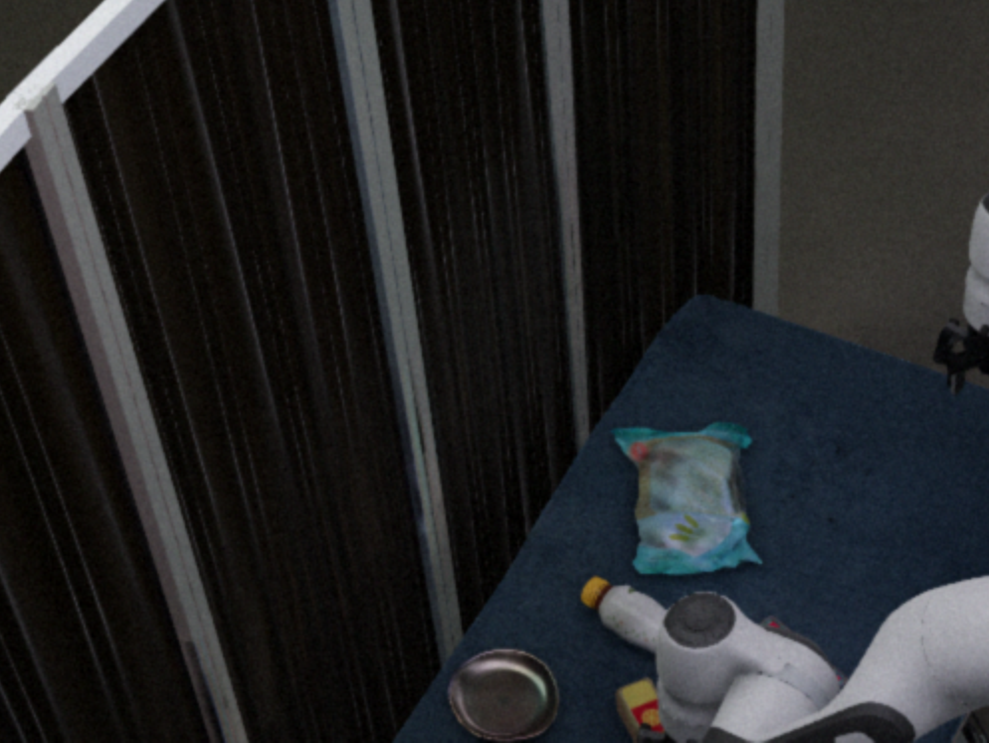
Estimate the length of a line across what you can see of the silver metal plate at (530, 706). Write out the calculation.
True size ≈ 13.8 cm
Opposite edges: (447, 695), (558, 695)
Size in the image = 558 - 447 = 111 px
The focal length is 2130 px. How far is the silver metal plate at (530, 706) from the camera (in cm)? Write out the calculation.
Depth = focal length × true size / size in the image = 2130 × 13.8 / 111 = 264.8 cm
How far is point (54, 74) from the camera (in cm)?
193.8
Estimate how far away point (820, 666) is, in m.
2.080
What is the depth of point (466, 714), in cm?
265.1
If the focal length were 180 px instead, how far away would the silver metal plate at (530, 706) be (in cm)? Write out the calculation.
Depth = focal length × true size / size in the image = 180 × 13.8 / 111 = 22.4 cm
